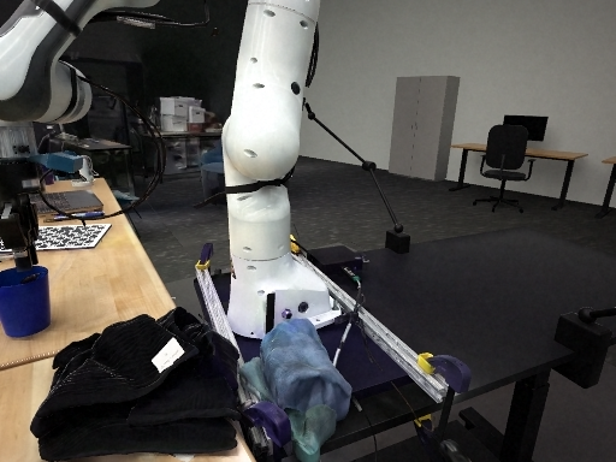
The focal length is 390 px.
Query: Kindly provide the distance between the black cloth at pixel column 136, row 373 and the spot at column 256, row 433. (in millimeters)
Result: around 168 millimeters
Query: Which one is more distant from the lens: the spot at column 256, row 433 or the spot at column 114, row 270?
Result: the spot at column 114, row 270
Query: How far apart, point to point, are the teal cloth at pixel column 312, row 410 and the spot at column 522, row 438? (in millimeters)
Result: around 1124 millimeters
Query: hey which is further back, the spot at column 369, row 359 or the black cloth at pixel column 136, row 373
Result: the spot at column 369, row 359
